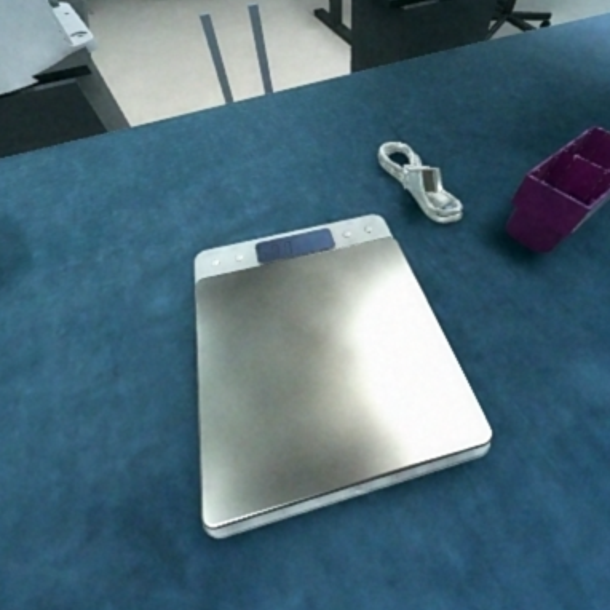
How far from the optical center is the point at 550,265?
15.7cm

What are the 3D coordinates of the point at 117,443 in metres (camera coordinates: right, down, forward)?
(-0.073, 0.054, 0.140)

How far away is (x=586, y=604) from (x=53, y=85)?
0.487 metres

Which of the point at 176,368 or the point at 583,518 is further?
the point at 176,368

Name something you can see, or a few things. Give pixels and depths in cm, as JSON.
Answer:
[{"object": "white coiled usb cable", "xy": [428, 186], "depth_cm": 16.6}, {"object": "digital scale", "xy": [344, 361], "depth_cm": 12.8}, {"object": "purple holder", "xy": [561, 179], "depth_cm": 15.6}]

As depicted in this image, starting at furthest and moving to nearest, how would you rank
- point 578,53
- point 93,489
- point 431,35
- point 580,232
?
point 431,35 → point 578,53 → point 580,232 → point 93,489

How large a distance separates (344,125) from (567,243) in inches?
6.70

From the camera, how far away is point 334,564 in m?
0.113

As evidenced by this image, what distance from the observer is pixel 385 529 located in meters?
0.115

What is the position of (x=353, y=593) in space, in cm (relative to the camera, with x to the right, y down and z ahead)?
(1.7, 9.0, 10.9)

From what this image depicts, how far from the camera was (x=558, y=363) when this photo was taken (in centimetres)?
13.4

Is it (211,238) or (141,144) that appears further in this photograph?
(141,144)

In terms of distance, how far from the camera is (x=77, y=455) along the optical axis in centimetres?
14.0

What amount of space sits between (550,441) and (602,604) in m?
0.045

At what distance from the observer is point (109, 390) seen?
0.498 feet

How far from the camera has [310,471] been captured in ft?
0.365

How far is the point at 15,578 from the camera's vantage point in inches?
4.85

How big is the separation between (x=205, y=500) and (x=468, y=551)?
8.8 cm
